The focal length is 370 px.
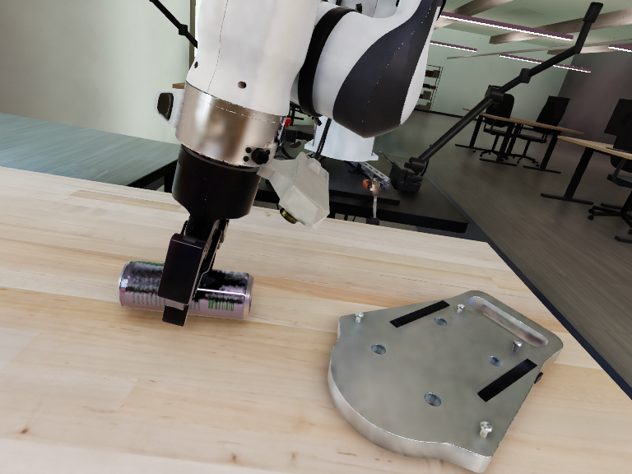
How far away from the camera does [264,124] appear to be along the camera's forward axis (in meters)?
0.299

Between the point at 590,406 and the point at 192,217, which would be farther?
the point at 590,406

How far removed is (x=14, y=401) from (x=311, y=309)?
11.40 inches

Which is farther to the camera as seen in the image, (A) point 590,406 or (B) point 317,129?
(B) point 317,129

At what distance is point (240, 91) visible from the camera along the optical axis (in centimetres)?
27.9

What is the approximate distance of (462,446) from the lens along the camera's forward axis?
29.1cm

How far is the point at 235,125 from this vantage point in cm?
28.9

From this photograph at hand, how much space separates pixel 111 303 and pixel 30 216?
275 millimetres

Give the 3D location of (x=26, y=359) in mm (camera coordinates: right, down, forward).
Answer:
(-254, 107, 327)

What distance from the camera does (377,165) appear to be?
1108 millimetres

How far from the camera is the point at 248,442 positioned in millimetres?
290

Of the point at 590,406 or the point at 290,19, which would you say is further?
the point at 590,406

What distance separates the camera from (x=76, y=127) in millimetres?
1136

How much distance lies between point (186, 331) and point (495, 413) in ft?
1.001

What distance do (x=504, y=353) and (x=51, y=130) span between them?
123.4cm

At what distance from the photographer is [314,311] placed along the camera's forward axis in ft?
1.506

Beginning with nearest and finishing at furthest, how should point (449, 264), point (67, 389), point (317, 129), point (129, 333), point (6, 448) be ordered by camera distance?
point (6, 448) < point (67, 389) < point (129, 333) < point (449, 264) < point (317, 129)

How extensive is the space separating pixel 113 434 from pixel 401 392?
0.234 metres

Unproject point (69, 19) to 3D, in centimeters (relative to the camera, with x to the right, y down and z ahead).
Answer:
(-105.1, -92.8, 158.7)

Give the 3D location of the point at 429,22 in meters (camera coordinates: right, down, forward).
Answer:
(0.100, -0.190, 0.331)

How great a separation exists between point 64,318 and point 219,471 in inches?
9.26

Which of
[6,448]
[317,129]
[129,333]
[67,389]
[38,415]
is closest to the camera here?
[6,448]

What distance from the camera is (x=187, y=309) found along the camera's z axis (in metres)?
0.352
